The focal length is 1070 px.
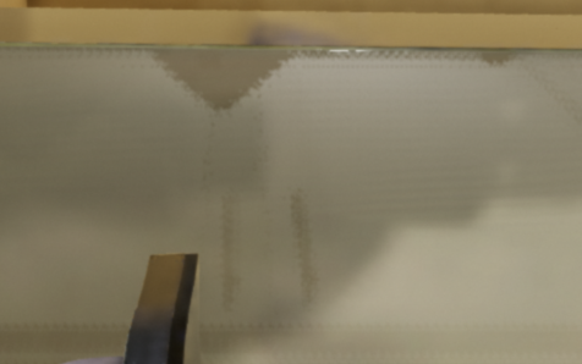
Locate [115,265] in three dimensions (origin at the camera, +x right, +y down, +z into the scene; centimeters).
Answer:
(-4.2, 2.0, 25.5)

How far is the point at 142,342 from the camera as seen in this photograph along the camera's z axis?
126mm

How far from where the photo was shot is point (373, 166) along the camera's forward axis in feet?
0.818

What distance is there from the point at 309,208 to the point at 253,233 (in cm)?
1.5

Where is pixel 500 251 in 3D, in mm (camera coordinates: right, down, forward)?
(51, 17, 259)

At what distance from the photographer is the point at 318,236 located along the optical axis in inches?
10.04

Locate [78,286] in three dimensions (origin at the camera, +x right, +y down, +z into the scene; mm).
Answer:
(-51, 25, 257)

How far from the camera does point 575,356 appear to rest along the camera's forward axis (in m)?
0.270

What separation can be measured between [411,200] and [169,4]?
0.182 metres

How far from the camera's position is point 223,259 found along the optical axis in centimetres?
25.6

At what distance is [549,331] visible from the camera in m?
0.267

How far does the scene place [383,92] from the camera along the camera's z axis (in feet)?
0.798

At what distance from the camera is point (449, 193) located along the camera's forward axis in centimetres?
25.3

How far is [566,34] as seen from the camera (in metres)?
0.256
